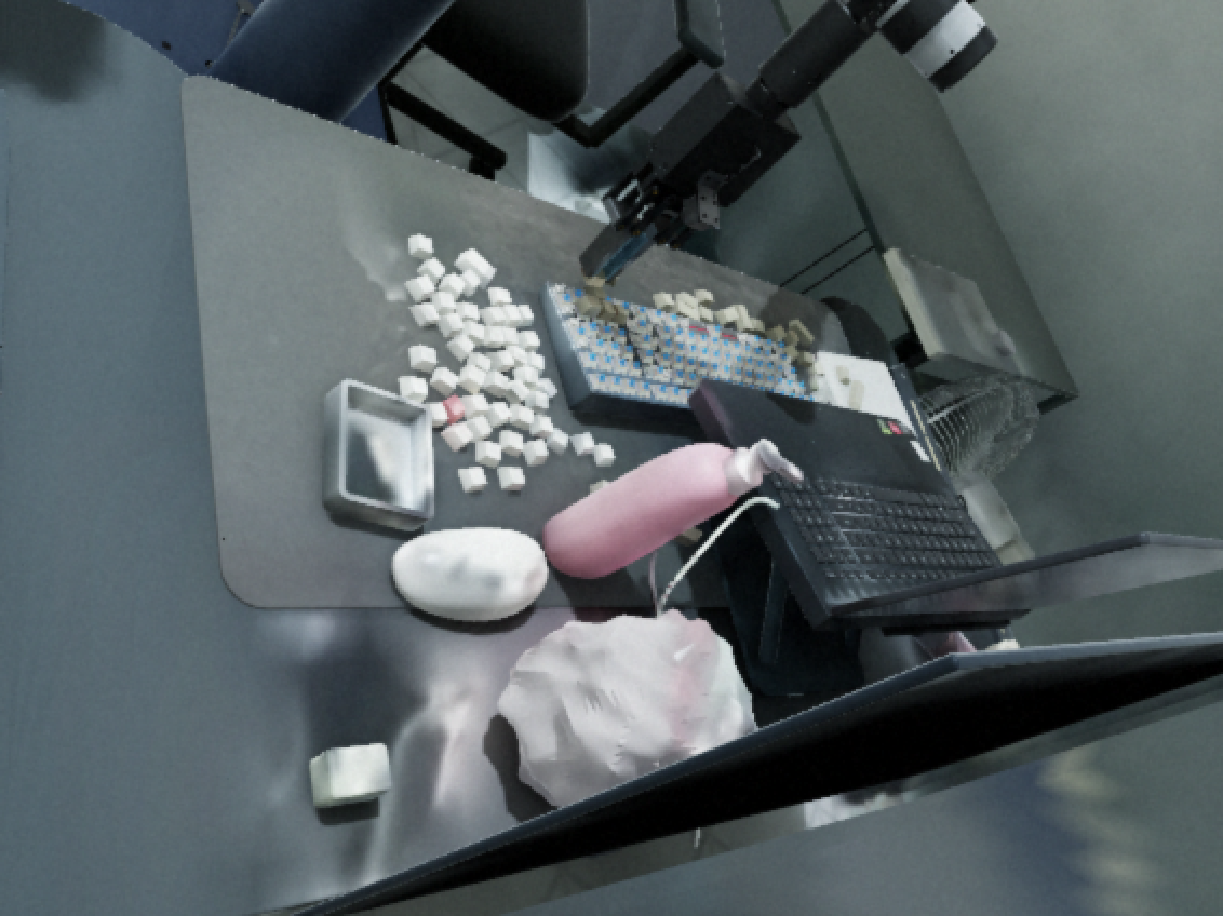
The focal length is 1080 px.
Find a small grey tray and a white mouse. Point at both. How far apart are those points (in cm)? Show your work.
Small grey tray: pixel (387, 491), depth: about 75.9 cm
White mouse: pixel (487, 573), depth: about 74.8 cm
Difference across the image: about 9.1 cm
Depth difference = 75.9 - 74.8 = 1.1 cm
Straight-line distance = sqrt(difference across the image^2 + depth difference^2) = sqrt(9.1^2 + 1.1^2) = 9.2 cm
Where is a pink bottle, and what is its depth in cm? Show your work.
Pixel: (629, 523)
Opposite edges: (622, 475), (661, 544)
Size in pixels = sqrt((661 - 622)^2 + (544 - 475)^2) = 79 px
Real size: about 6.0 cm
Depth = focal length * real size / size in pixels = 1080 * 6.0 / 79 = 82.0 cm
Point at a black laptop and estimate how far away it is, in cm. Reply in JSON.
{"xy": [889, 545], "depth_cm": 96.8}
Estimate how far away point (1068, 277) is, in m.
2.238
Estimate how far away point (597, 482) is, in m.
0.919
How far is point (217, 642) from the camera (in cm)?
62.3
